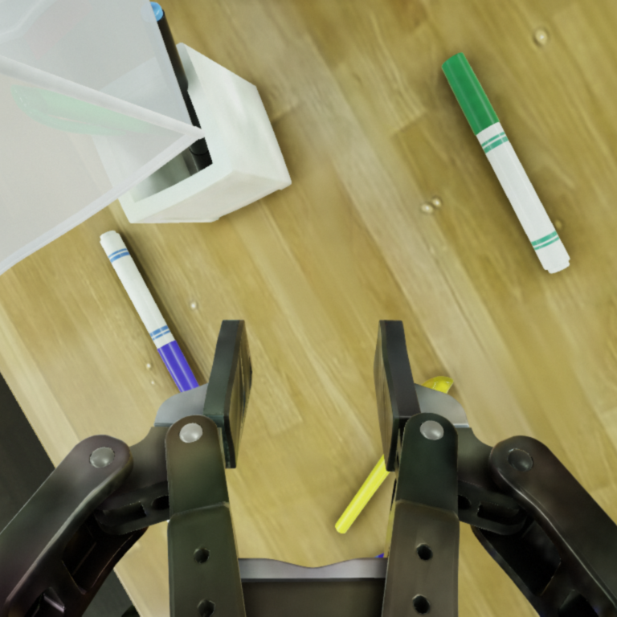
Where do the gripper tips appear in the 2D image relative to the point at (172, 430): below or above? above
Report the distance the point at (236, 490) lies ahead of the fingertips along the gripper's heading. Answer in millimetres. 108
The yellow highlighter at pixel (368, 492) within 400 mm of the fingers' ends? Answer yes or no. yes
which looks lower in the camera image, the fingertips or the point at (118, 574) the point at (118, 574)
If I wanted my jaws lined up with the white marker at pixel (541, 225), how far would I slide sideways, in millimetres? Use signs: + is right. 131
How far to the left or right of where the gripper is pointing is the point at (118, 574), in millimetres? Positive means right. -166
